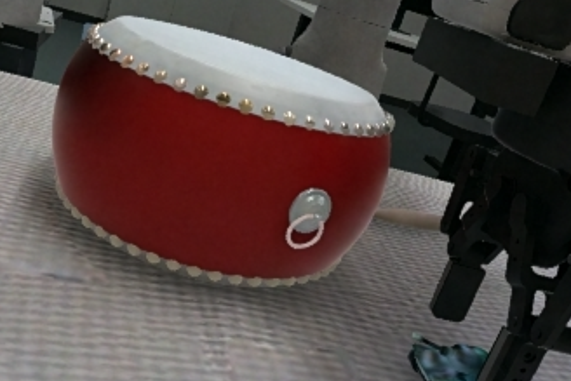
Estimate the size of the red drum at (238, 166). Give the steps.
True span ≈ 21.5 cm
Edge pixels: (54, 105), (374, 212)
Span in pixels = √((374 - 54)² + (212 - 105)²) = 337 px
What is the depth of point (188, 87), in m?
0.360
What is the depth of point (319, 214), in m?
0.373
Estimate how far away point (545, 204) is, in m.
0.319
